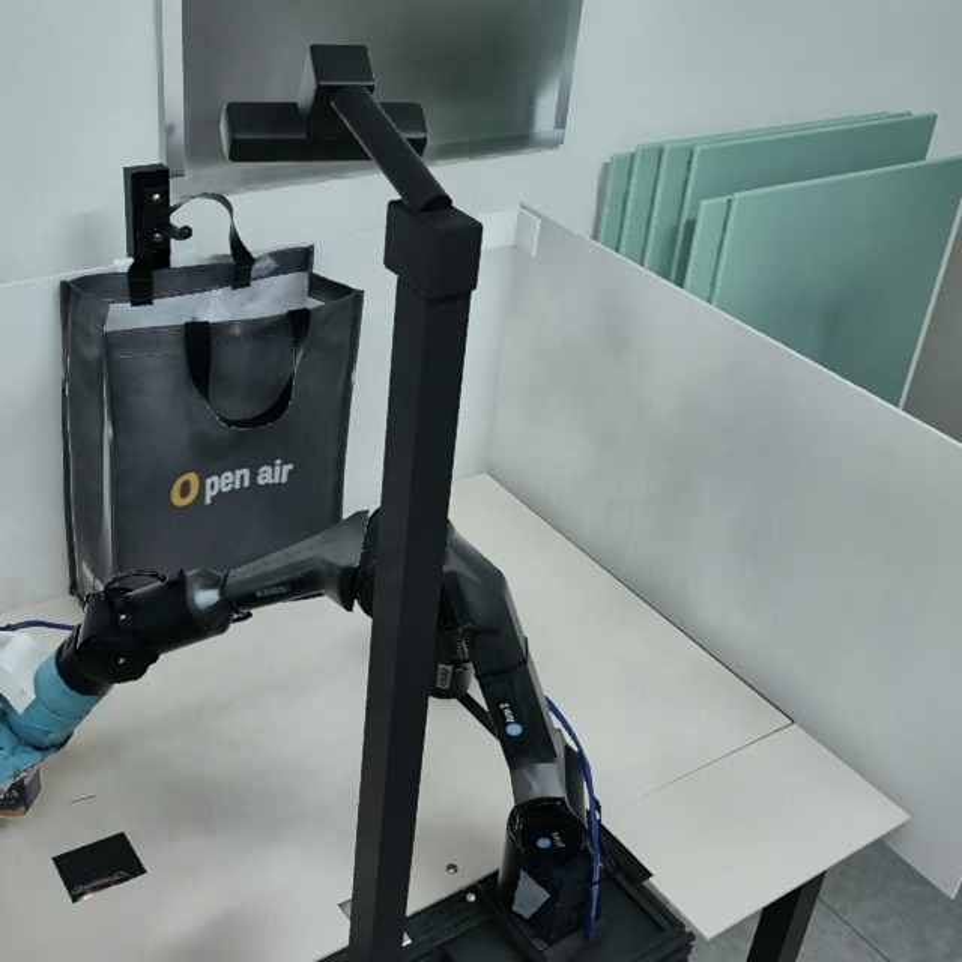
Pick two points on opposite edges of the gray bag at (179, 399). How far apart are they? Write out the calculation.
Real size ≈ 31.3 cm
Endpoints: (61, 401), (351, 397)
Size in the image = √((351 - 61)² + (401 - 397)²) = 290 px
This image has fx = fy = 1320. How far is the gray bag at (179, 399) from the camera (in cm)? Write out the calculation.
Distance from the camera = focal length × real size / size in the image = 1320 × 31.3 / 290 = 142.5 cm
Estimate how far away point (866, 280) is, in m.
2.13
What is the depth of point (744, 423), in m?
1.46
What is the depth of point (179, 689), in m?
1.44
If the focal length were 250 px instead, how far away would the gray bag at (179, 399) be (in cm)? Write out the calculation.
Distance from the camera = focal length × real size / size in the image = 250 × 31.3 / 290 = 27.0 cm
